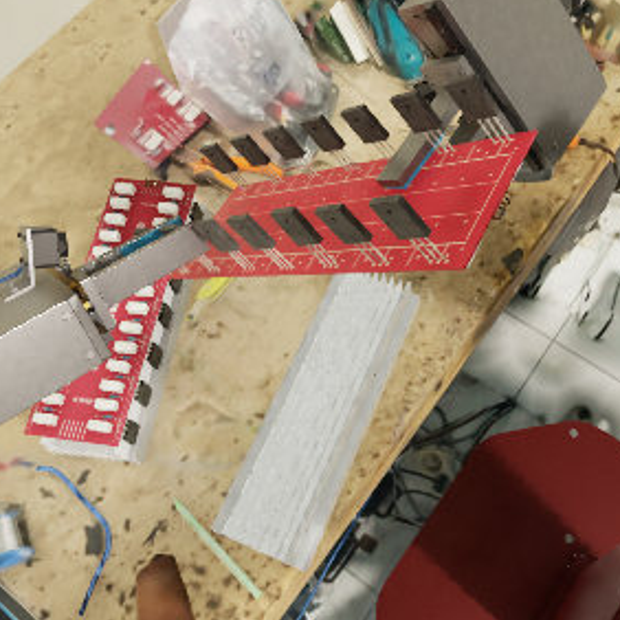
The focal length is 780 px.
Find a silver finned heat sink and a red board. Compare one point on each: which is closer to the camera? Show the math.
Silver finned heat sink: at (278, 482), depth ≈ 75.0 cm
Red board: at (155, 137), depth ≈ 98.6 cm
Depths: 75.0 < 98.6
Closer: silver finned heat sink
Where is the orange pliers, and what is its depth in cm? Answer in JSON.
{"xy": [190, 159], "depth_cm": 97.8}
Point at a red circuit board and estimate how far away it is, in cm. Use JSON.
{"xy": [396, 229], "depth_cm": 38.9}
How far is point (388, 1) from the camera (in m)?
1.050
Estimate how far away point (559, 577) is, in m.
1.114
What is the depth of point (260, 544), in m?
0.725
